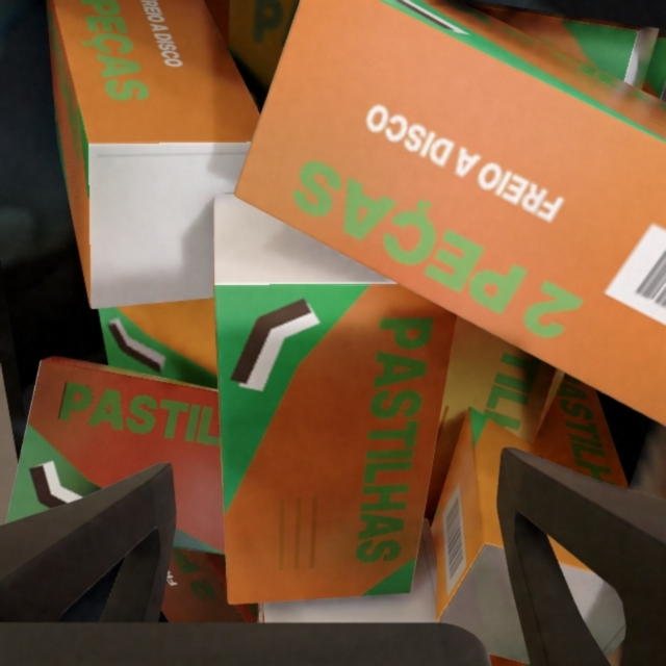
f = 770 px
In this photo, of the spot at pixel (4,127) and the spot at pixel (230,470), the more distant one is the spot at pixel (4,127).
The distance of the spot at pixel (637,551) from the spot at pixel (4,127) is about 0.21 metres.
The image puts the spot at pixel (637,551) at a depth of 0.09 metres.
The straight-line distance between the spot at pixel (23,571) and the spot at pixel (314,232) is 0.08 metres.
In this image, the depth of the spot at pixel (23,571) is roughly 0.09 metres.
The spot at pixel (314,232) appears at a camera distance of 0.15 metres.
